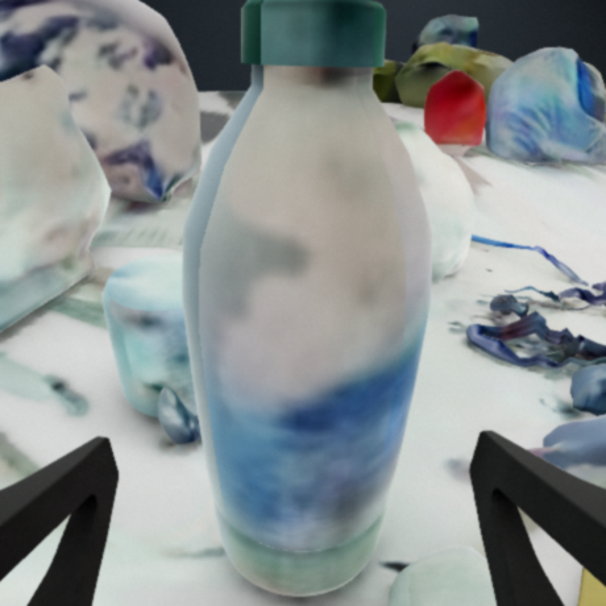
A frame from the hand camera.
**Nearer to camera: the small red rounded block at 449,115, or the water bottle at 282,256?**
Pretty sure it's the water bottle.

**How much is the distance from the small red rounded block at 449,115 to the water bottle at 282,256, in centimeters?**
79.3 cm

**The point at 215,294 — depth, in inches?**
Maybe 4.2 in.

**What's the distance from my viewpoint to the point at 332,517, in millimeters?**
Somewhere near 139 mm.

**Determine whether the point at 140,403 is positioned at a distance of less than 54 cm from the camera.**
Yes

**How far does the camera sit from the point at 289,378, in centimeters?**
It's roughly 10.8 cm from the lens.

